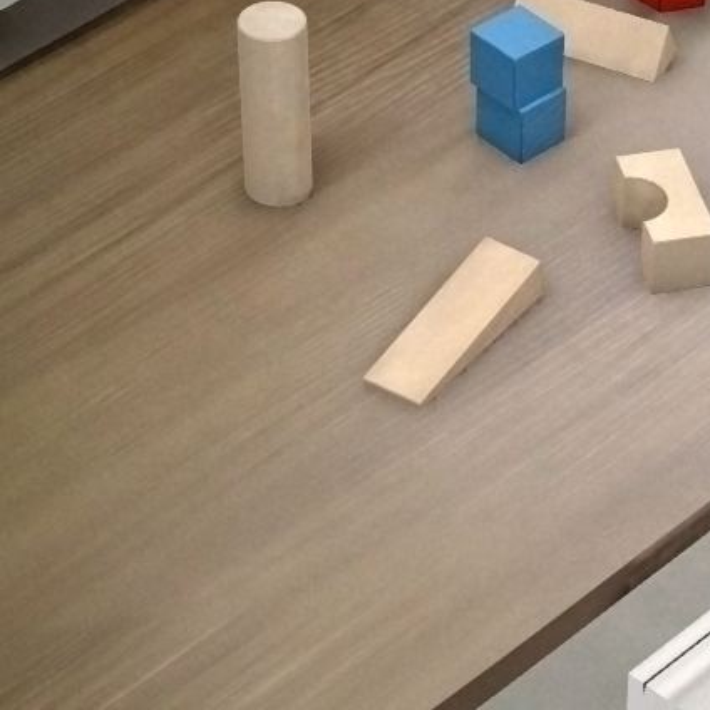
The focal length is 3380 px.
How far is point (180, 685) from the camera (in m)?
1.258
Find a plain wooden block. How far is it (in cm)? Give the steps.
Position in the image: (434, 347)
Endpoints: (428, 302), (482, 349)
Apparent size = √((482 - 428)² + (349 - 302)²) = 72 px
Physical size ≈ 3.1 cm
Depth = focal length · physical size / apparent size = 3380 · 3.1 / 72 = 145.5 cm
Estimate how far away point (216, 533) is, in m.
1.320
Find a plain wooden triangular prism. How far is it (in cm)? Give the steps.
Position in the image: (645, 57)
Endpoints: (585, 61), (601, 6)
Apparent size = √((601 - 585)² + (61 - 6)²) = 57 px
Physical size ≈ 2.7 cm
Depth = focal length · physical size / apparent size = 3380 · 2.7 / 57 = 160.1 cm
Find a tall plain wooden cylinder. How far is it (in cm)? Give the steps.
Position in the image: (275, 114)
Endpoints: (241, 106), (309, 102)
Apparent size = √((309 - 241)² + (106 - 102)²) = 68 px
Physical size ≈ 2.9 cm
Depth = focal length · physical size / apparent size = 3380 · 2.9 / 68 = 144.1 cm
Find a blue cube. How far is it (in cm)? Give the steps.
Position in the image: (516, 36)
Endpoints: (496, 16), (537, 98)
Apparent size = √((537 - 496)² + (98 - 16)²) = 92 px
Physical size ≈ 4.0 cm
Depth = focal length · physical size / apparent size = 3380 · 4.0 / 92 = 147.0 cm
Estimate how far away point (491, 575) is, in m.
1.308
